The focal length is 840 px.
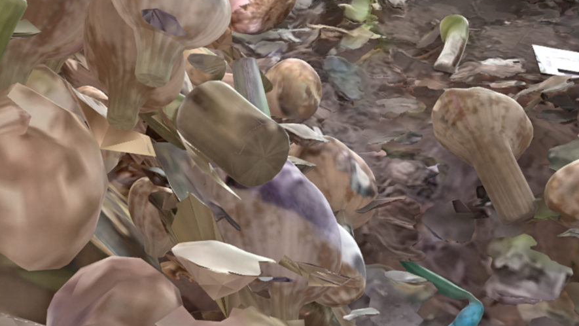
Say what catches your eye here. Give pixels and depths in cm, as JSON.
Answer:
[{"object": "cut garlic stalk", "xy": [452, 36], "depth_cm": 58.6}, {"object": "brownish garlic bulb", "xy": [494, 128], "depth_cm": 45.4}]

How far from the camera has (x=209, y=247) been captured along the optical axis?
23.3 centimetres

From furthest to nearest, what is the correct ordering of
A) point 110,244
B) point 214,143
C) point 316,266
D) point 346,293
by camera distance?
point 110,244
point 346,293
point 316,266
point 214,143

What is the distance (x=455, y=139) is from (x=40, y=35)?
0.825ft

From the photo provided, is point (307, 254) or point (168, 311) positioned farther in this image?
point (307, 254)

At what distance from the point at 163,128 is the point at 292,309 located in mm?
86

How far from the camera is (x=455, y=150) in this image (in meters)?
0.471

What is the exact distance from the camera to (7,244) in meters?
0.260

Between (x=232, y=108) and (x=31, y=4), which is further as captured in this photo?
(x=31, y=4)

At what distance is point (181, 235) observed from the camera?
259mm

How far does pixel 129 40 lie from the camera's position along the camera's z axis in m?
0.264

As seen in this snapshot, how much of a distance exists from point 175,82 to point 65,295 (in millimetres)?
76

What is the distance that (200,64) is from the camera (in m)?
0.228

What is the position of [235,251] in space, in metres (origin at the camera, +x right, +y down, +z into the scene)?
(-0.015, 0.025, 0.238)

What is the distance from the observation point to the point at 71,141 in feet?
0.876

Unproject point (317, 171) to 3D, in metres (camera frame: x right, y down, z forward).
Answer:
(0.014, 0.004, 0.419)

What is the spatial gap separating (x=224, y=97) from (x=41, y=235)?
3.42 inches

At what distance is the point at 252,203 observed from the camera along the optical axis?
0.307 m
